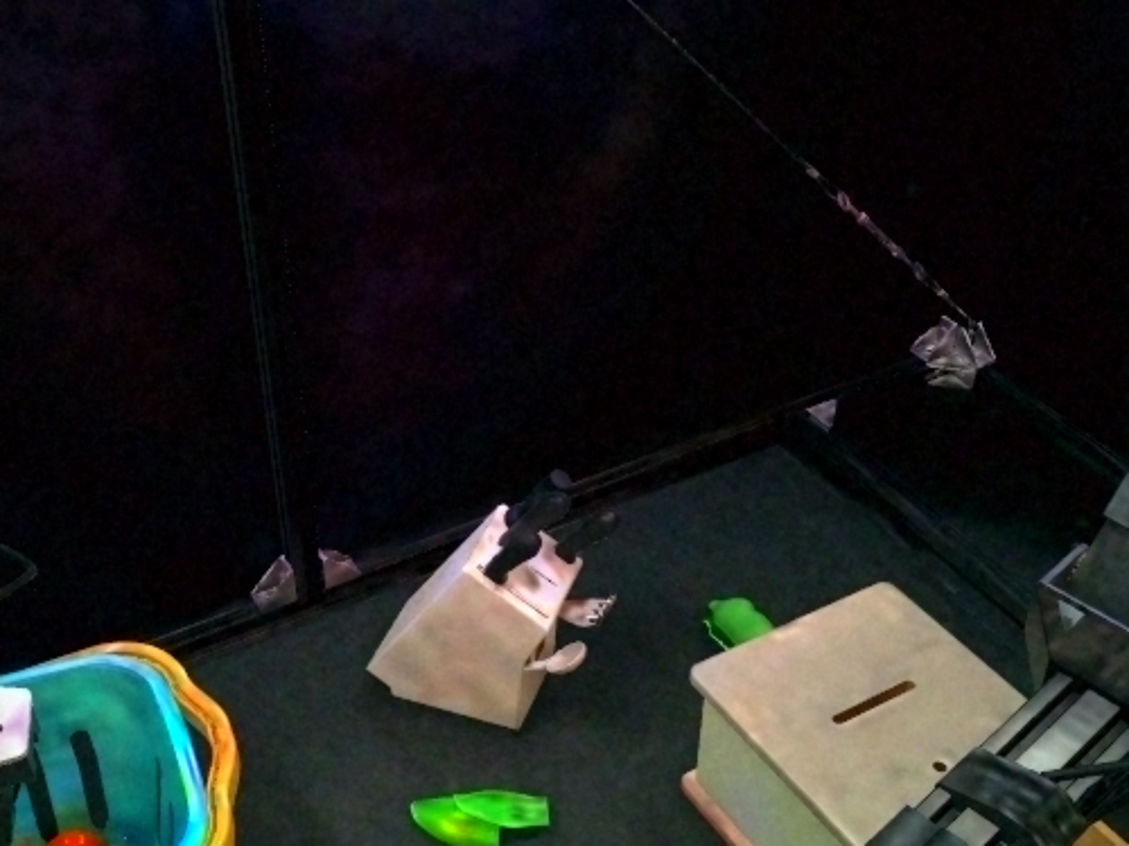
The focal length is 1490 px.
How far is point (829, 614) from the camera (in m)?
0.90
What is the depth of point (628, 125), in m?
0.98
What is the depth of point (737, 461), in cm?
119.1
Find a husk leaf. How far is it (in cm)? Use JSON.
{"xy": [504, 802], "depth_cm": 91.3}
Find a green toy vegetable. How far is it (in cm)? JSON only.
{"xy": [434, 820], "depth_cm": 91.6}
